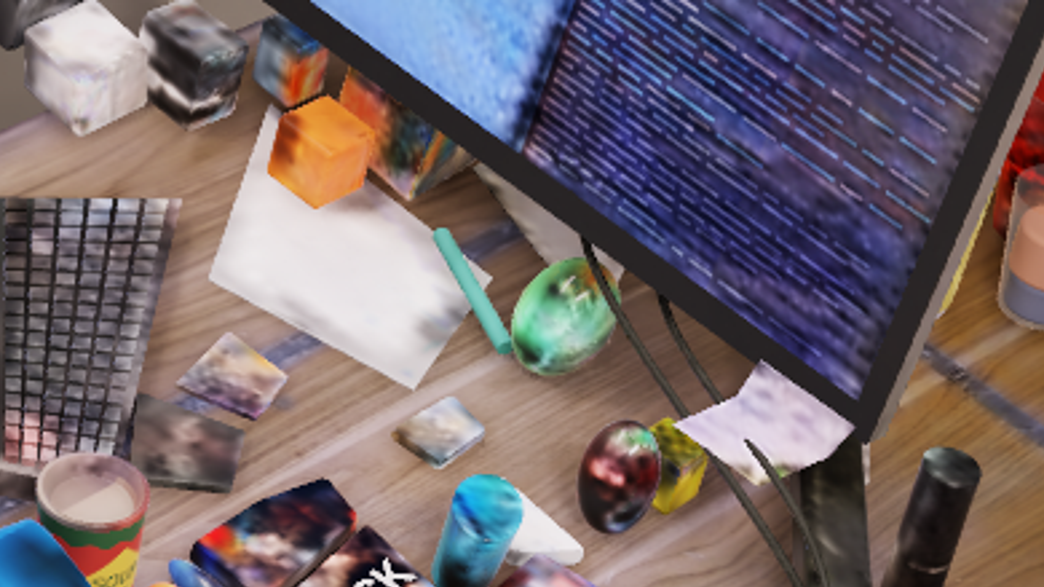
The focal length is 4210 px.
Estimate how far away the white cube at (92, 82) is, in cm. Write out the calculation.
Actual size ≈ 8.0 cm
Opposite edges: (58, 13), (112, 121)
Size in pixels = sqrt((112 - 58)^2 + (121 - 13)^2) = 121 px
Depth = focal length * actual size / size in pixels = 4210 * 8.0 / 121 = 278.3 cm
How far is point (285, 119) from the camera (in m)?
2.733
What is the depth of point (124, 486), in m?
2.384
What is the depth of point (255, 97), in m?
2.827
